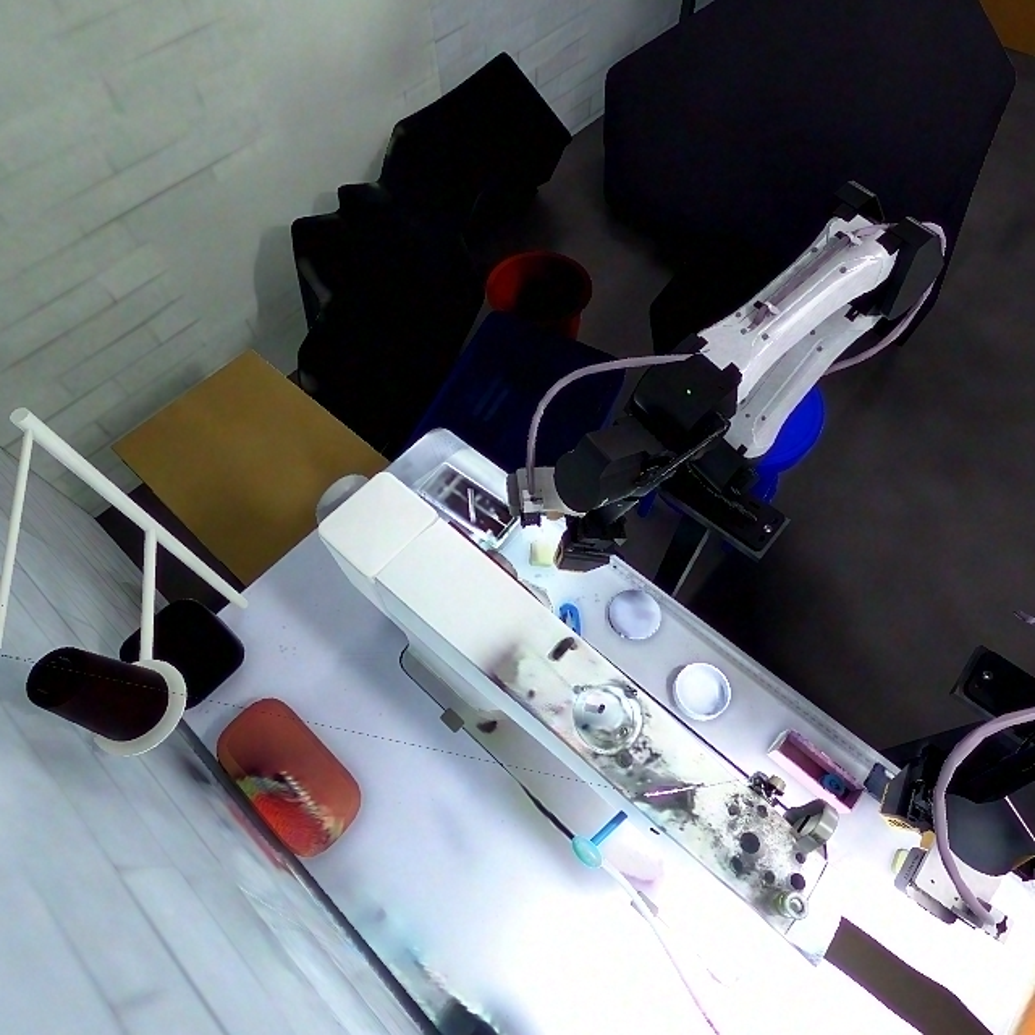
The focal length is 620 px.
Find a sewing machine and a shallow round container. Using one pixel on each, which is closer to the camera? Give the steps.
Sewing machine: pixel (636, 757), depth ≈ 51.8 cm
Shallow round container: pixel (709, 691), depth ≈ 76.5 cm
Comparison: 51.8 < 76.5
Closer to the camera: sewing machine
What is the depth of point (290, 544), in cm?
104.5
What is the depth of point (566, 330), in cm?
173.8
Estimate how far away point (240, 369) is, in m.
1.232
